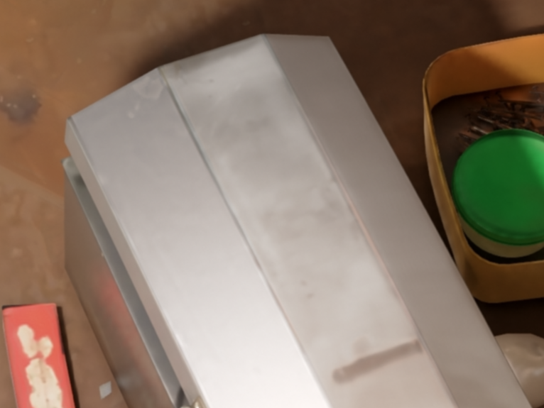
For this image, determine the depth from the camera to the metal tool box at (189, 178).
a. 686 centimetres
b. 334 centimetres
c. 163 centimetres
c. 163 centimetres
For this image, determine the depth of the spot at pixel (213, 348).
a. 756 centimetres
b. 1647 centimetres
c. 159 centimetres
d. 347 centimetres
c. 159 centimetres
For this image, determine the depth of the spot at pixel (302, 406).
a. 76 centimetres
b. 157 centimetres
b. 157 centimetres
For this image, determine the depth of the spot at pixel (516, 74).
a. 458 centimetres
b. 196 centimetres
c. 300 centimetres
b. 196 centimetres
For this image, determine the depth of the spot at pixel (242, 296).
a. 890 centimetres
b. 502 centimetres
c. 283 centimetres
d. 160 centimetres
d. 160 centimetres
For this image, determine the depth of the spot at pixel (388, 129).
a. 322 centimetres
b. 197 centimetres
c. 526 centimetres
b. 197 centimetres
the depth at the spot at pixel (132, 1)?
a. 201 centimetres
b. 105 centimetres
a. 201 centimetres
